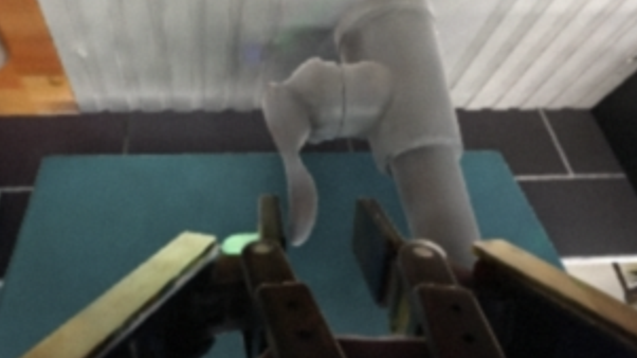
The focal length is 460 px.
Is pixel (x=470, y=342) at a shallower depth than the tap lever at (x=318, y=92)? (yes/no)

yes

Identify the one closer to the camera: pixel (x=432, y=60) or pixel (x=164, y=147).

For pixel (x=432, y=60) versus pixel (x=164, y=147), closer to the camera is pixel (x=432, y=60).

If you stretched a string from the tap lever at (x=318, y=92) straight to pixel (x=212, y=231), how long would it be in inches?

Taking depth into account, the tap lever at (x=318, y=92) and pixel (x=212, y=231) are 3.0 inches apart.

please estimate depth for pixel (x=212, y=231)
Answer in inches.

Pixel (x=212, y=231) sits 7.9 inches from the camera.

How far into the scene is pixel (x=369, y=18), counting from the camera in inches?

From the viewpoint of this photo, pixel (x=369, y=18) is 8.3 inches away.

